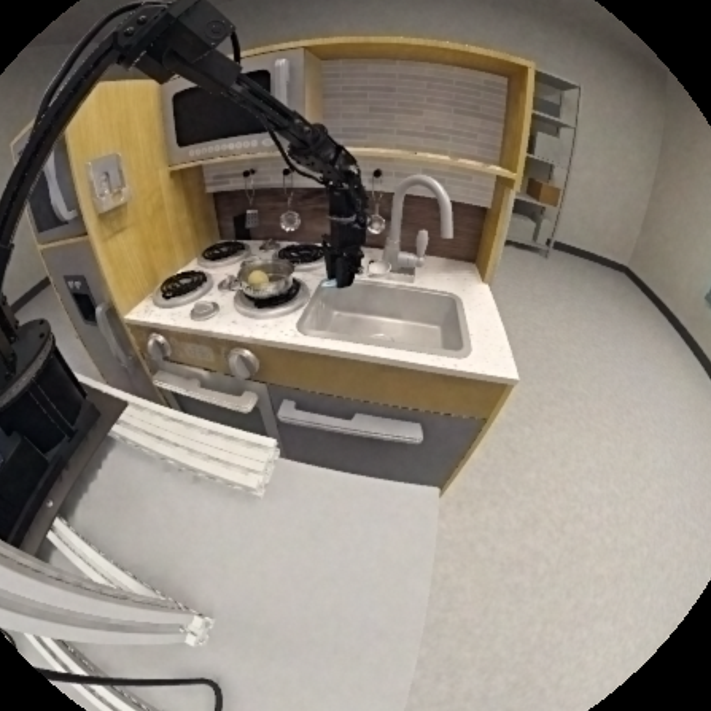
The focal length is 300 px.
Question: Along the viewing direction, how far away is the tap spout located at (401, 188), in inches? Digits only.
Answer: 17.9

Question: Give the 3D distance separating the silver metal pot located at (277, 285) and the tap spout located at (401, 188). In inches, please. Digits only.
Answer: 10.5

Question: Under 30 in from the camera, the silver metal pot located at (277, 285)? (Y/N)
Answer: Y

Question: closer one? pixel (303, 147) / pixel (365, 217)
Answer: pixel (303, 147)

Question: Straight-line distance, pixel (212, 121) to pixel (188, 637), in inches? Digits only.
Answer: 27.4

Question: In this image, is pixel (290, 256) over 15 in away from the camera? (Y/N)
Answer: Y

